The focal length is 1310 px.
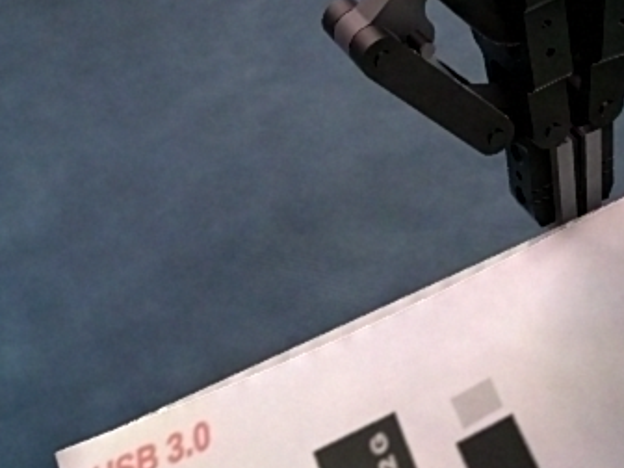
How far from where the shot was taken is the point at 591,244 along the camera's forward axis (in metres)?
0.379

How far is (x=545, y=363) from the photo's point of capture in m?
0.366

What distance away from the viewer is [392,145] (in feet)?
1.550

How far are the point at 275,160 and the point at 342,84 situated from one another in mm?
40

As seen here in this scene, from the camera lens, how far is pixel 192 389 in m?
0.440

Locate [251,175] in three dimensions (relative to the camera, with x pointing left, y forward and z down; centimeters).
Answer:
(2.2, 47.8, -2.1)

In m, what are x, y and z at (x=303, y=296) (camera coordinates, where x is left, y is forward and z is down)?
(0.003, 0.449, 0.021)

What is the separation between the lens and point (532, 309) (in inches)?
14.72

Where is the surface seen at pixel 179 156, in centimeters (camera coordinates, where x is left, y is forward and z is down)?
(4.9, 48.8, -2.9)

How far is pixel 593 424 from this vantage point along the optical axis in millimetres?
355

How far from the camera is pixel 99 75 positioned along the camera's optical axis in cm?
51.6

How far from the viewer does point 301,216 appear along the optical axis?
465 millimetres

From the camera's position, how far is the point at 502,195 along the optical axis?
453 mm
